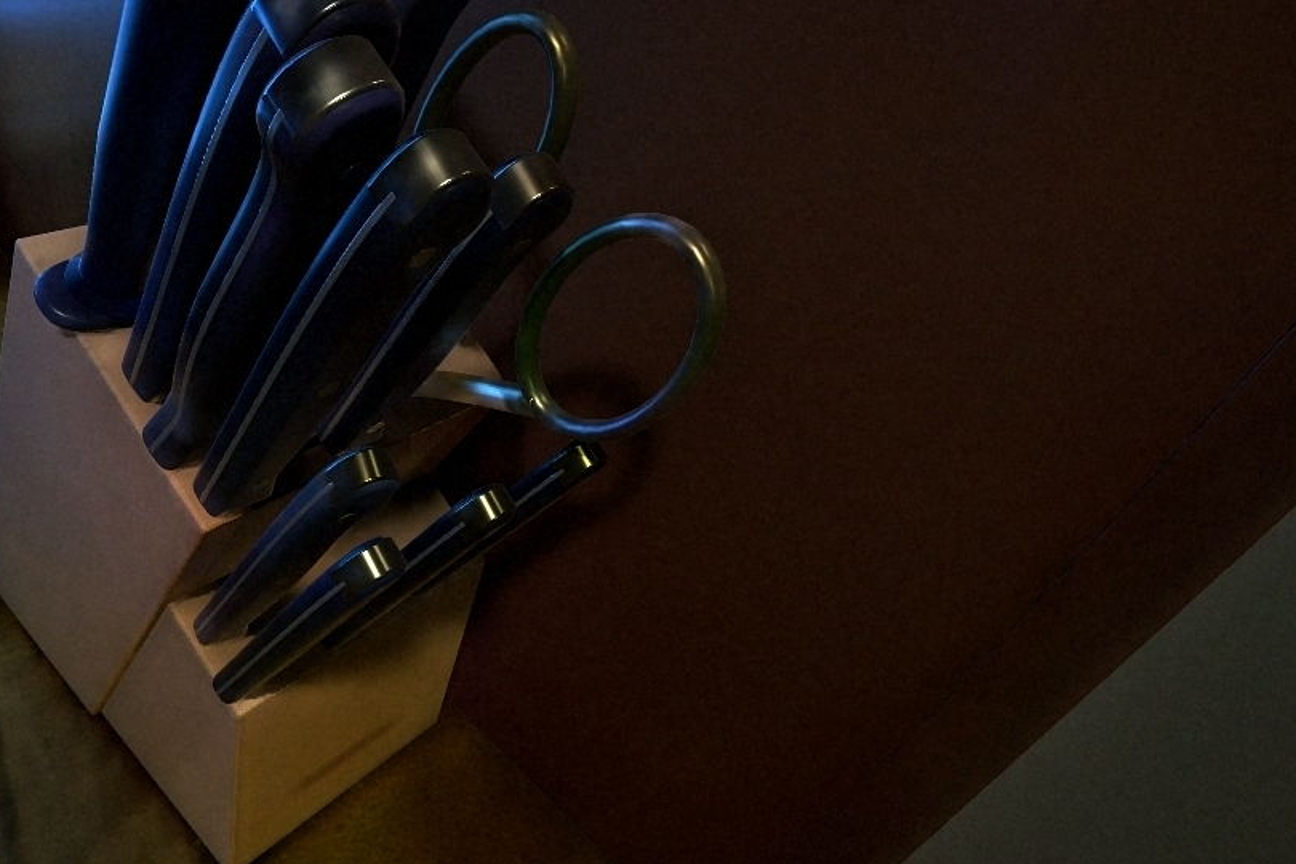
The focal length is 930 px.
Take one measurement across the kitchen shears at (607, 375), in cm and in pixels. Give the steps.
Actual size ≈ 4.3 cm
Edges: (530, 294), (653, 423)
Size in pixels = √((653 - 530)² + (423 - 294)²) = 178 px
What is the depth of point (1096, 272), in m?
0.188
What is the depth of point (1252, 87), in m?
0.161
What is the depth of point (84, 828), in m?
0.345
